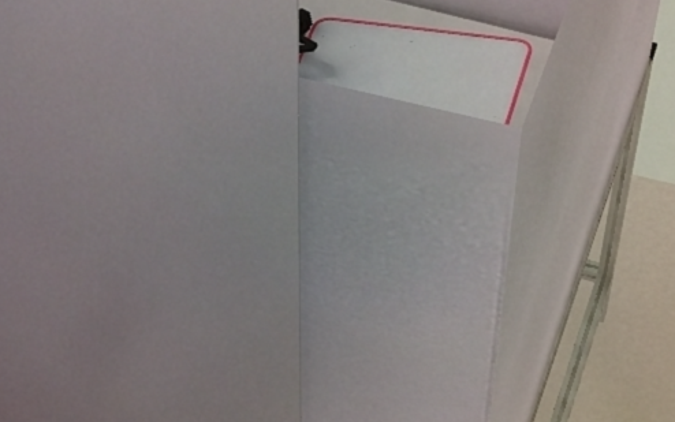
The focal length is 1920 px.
Say the depth of the spot at column 26, row 359. Give it in metres. Return JSON. -> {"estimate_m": 2.45}
How far does the camera sit from the spot at column 570, row 400 in metres? Return JSON. -> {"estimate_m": 3.61}
quick check: the spot at column 469, row 276 or the spot at column 571, row 369 closer to cam? Return JSON. -> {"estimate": "spot at column 469, row 276"}
